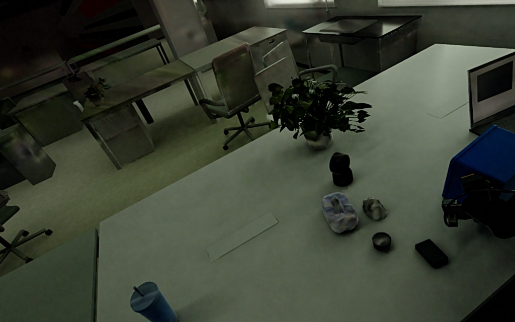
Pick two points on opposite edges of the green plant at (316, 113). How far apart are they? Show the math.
Actual size ~ 43.2 cm
Opposite edges: (273, 107), (365, 120)
Size in the image = sqrt((365 - 273)**2 + (120 - 107)**2) = 93 px
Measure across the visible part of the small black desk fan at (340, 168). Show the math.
Actual size ~ 14.8 cm
Opposite edges: (337, 151), (344, 186)
Size in the image = sqrt((344 - 337)**2 + (186 - 151)**2) = 36 px
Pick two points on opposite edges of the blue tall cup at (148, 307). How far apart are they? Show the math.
Actual size ~ 8.0 cm
Opposite edges: (140, 313), (164, 298)
Size in the image = sqrt((164 - 140)**2 + (313 - 298)**2) = 28 px
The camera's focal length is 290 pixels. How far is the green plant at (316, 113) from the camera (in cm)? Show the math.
Distance = focal length * actual size / size in the image = 290 * 43.2 / 93 = 134.7 cm
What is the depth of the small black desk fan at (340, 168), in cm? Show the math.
Distance = focal length * actual size / size in the image = 290 * 14.8 / 36 = 119.2 cm
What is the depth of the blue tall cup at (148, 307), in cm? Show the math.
Distance = focal length * actual size / size in the image = 290 * 8.0 / 28 = 82.9 cm
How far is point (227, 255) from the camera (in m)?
1.08
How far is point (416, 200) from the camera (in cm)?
102.7
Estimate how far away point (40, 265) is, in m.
1.34
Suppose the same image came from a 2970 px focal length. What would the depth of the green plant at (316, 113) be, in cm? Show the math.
Distance = focal length * actual size / size in the image = 2970 * 43.2 / 93 = 1379.6 cm
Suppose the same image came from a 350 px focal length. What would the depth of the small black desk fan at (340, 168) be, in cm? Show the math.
Distance = focal length * actual size / size in the image = 350 * 14.8 / 36 = 143.9 cm
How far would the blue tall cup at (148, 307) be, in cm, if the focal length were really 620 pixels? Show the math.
Distance = focal length * actual size / size in the image = 620 * 8.0 / 28 = 177.1 cm
